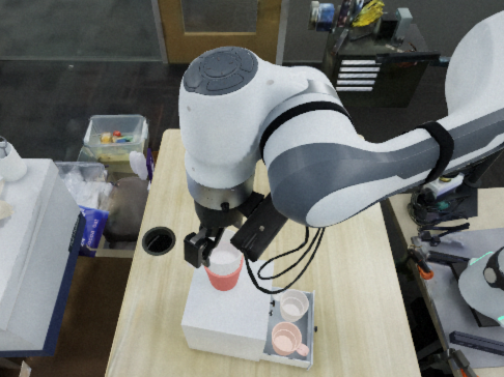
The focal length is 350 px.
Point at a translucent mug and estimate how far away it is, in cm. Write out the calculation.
Location: (300, 302)
Endpoints: (280, 309), (306, 297)
Apparent size = sqrt((306 - 280)^2 + (309 - 297)^2) = 29 px
Actual size: about 6.6 cm
Depth = focal length * actual size / apparent size = 350 * 6.6 / 29 = 79.7 cm
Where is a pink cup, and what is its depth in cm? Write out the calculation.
Location: (283, 336)
Endpoints: (290, 322), (290, 353)
Apparent size = 353 - 322 = 31 px
Actual size: about 6.5 cm
Depth = focal length * actual size / apparent size = 350 * 6.5 / 31 = 73.4 cm
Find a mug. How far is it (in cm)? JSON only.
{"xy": [10, 173], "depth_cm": 93.6}
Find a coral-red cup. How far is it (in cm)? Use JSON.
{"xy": [223, 282], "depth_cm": 65.9}
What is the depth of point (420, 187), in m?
1.118
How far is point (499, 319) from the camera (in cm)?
85.7
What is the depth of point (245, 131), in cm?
34.7
